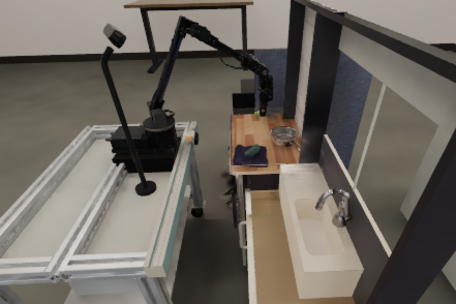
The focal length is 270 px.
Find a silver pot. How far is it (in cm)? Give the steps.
Location: (292, 134)
Opposite edges: (270, 134), (297, 138)
Span in the image = √((297 − 270)² + (138 − 134)²) = 27 px
Physical span ≈ 9.5 cm
Distance from the camera = focal length × physical span / span in the image = 270 × 9.5 / 27 = 95.0 cm
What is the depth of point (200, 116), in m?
2.298
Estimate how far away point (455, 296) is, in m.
1.008
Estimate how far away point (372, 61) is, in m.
0.434
